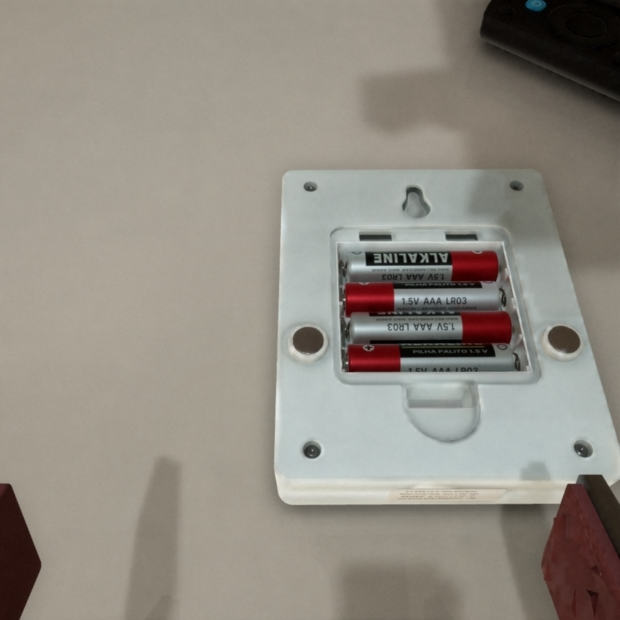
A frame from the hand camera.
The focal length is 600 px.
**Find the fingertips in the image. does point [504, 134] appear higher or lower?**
In the image, point [504, 134] appears higher than the fingertips.

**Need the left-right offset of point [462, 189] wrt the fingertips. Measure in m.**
Just about 0.050 metres to the right.

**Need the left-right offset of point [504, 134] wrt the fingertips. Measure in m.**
Just about 0.081 metres to the right.

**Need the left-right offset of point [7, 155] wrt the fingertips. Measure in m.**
Just about 0.113 metres to the left.

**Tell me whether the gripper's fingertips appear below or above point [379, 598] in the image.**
The gripper's fingertips appear above point [379, 598] in the image.

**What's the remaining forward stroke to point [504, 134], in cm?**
17.4 centimetres more.

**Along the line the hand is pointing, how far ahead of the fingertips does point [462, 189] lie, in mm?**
111 millimetres in the pointing direction.

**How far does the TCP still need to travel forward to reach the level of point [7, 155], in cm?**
16.4 centimetres.

